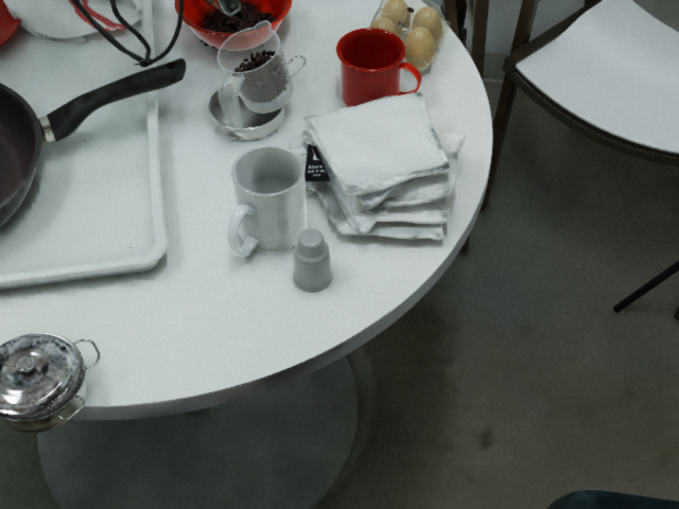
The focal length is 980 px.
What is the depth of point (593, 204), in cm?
222.6
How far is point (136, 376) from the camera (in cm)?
103.6
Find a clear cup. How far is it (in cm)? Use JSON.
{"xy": [261, 94], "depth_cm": 124.6}
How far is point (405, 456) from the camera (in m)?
1.789
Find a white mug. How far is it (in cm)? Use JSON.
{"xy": [278, 206], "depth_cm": 109.5}
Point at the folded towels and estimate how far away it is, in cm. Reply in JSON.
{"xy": [382, 128], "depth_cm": 119.9}
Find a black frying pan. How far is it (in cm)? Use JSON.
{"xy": [23, 121], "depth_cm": 123.0}
